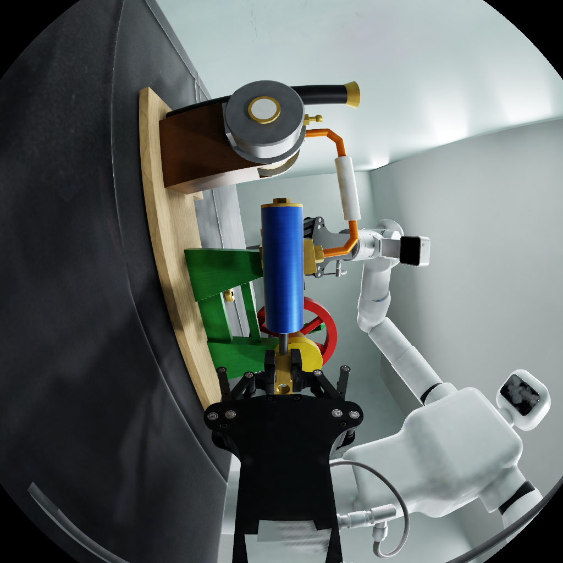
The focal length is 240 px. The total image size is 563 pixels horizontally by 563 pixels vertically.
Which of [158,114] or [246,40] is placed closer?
[158,114]

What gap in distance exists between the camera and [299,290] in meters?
0.158

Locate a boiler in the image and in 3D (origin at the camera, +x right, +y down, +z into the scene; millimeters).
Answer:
[248, 122], at (-22, -107, 135)

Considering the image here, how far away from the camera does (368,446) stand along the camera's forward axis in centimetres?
39.7

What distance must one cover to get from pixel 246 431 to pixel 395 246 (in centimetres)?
32.9

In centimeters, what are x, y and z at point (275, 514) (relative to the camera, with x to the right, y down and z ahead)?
(-0.3, 9.6, 6.5)

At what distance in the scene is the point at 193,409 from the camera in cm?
18.8

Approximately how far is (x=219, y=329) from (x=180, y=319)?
2.29 inches

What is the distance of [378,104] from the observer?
106.5cm

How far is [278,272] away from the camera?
151mm

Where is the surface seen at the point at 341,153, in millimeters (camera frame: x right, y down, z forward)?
(55, -118, 192)

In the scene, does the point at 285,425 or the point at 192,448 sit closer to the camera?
the point at 285,425

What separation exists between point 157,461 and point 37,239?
0.480 feet

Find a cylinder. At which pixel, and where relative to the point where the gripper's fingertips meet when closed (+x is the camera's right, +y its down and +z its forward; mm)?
[288, 276], offset (3, -63, -30)

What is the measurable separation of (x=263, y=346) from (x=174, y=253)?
122 millimetres

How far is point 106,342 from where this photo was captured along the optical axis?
4.04 inches

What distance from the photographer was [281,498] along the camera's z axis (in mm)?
73

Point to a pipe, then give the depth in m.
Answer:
[341,167], 0.194 m

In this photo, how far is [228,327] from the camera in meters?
0.235

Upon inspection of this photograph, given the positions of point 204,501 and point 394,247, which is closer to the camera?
point 204,501
